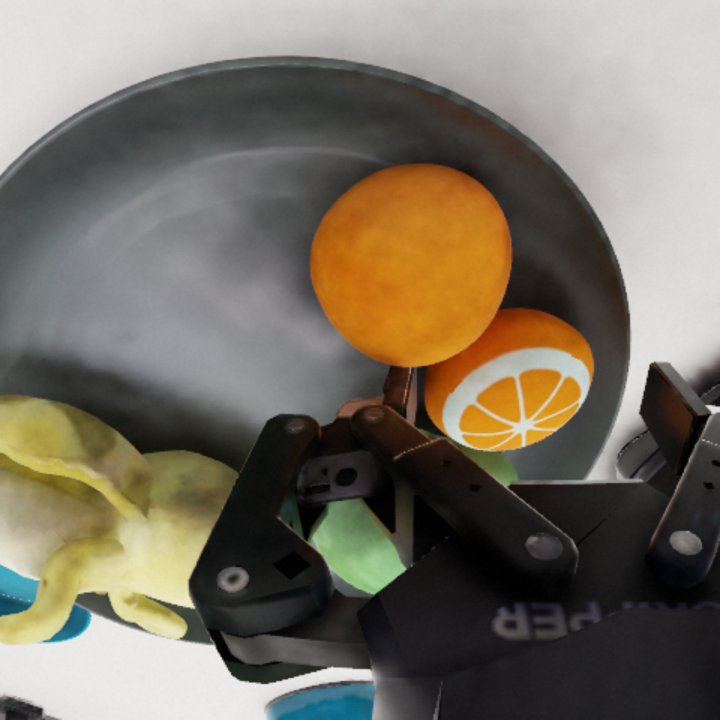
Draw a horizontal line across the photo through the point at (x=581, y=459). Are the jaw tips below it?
No.
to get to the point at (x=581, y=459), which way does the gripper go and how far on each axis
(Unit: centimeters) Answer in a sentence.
Shift 3.0 cm to the right, 5.0 cm down and 1.4 cm forward.
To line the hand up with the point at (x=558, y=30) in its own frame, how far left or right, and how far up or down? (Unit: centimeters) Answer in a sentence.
To center the point at (x=558, y=30) on the tool axis, the gripper moves 0.5 cm to the right and 11.7 cm up.
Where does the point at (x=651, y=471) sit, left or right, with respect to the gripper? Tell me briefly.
Right, judging by the image.
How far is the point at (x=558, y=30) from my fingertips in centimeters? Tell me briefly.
11.7 cm.
